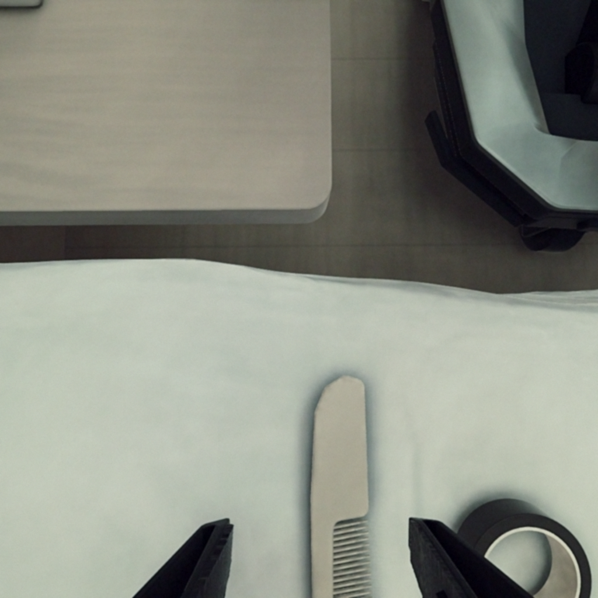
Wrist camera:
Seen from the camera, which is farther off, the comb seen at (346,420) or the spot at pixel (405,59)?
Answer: The spot at pixel (405,59)
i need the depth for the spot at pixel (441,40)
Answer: 537 millimeters
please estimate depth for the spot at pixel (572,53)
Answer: 551 millimeters
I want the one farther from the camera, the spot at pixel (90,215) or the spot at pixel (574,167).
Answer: The spot at pixel (574,167)
